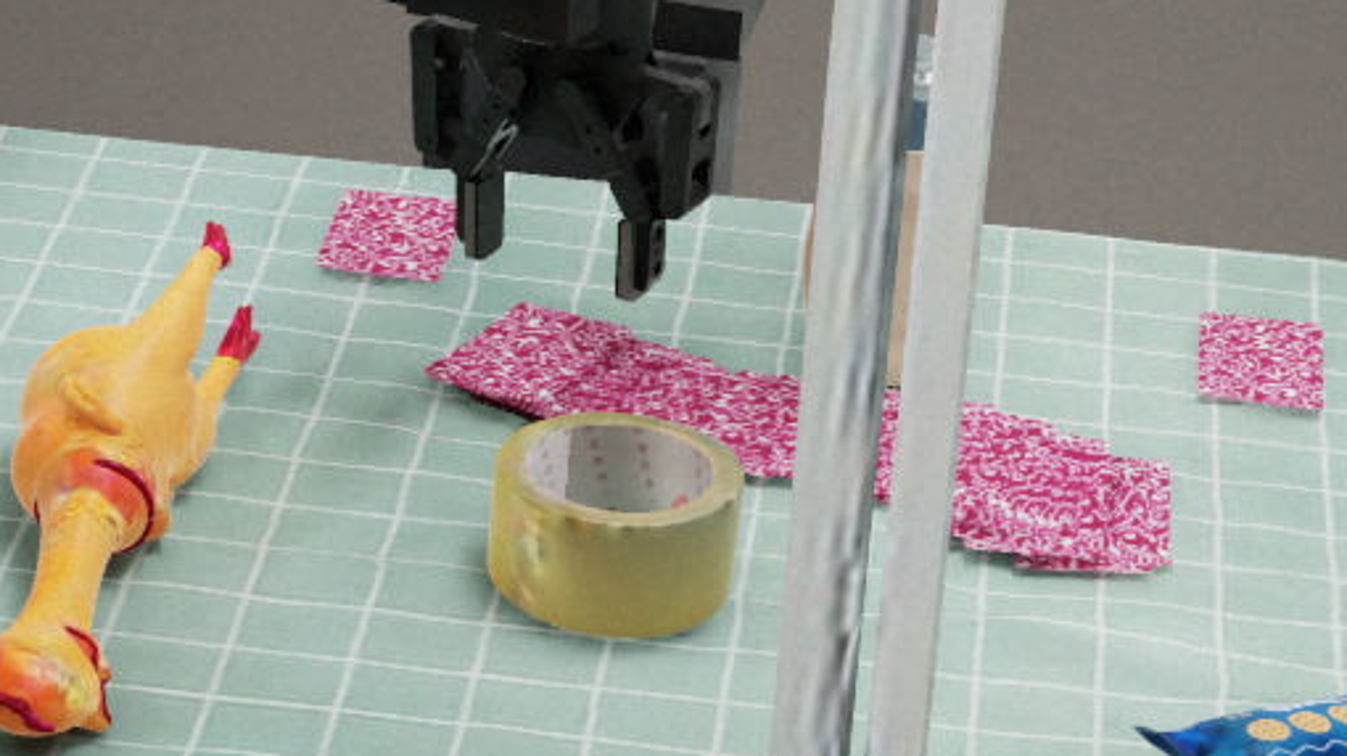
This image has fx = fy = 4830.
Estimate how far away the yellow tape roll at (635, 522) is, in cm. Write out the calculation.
Physical size ≈ 9.8 cm
Edges: (491, 511), (739, 539)
Size in pixels = √((739 − 491)² + (539 − 511)²) = 250 px
Distance = focal length × physical size / size in pixels = 4830 × 9.8 / 250 = 189.3 cm
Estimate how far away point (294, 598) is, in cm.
189.4
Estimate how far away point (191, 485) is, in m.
1.966
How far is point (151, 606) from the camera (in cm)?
187.6
